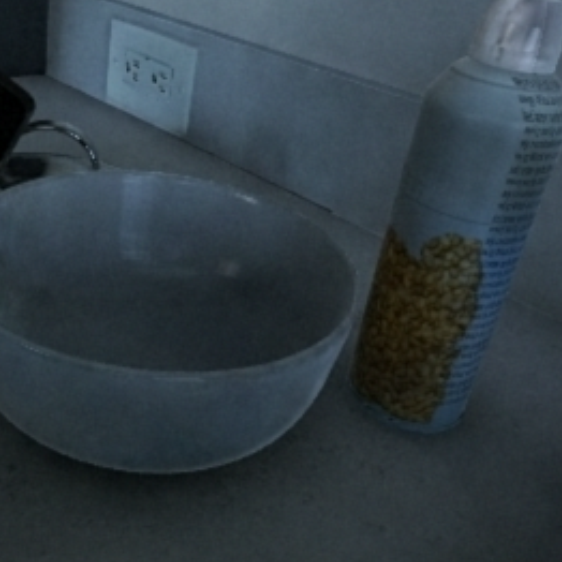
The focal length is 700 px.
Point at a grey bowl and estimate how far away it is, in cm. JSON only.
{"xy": [138, 320], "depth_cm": 36.7}
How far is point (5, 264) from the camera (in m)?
0.351
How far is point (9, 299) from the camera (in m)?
0.352
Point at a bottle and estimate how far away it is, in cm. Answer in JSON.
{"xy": [496, 129], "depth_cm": 26.0}
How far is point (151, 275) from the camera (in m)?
0.400
